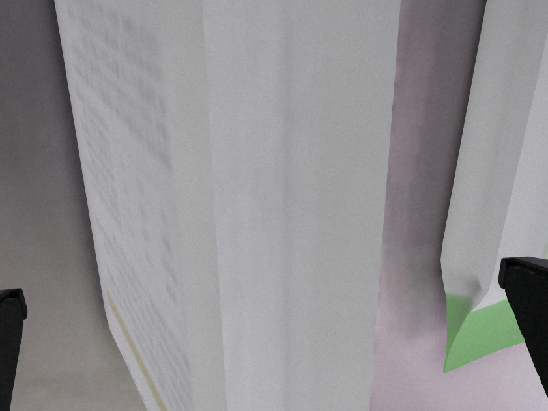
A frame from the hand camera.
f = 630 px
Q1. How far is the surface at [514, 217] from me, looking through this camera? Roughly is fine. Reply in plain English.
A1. Approximately 27 centimeters.

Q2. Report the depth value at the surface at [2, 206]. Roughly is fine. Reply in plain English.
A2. Looks like 20 centimeters.

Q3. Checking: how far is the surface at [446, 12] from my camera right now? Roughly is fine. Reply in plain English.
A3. Around 26 centimeters.

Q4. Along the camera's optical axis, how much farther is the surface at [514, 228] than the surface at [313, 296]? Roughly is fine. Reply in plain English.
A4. It's 15 centimeters deeper.

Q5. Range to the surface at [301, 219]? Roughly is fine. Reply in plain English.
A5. Roughly 11 centimeters from the viewpoint.

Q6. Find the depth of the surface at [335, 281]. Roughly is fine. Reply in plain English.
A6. The camera is 12 centimeters from the surface at [335, 281].

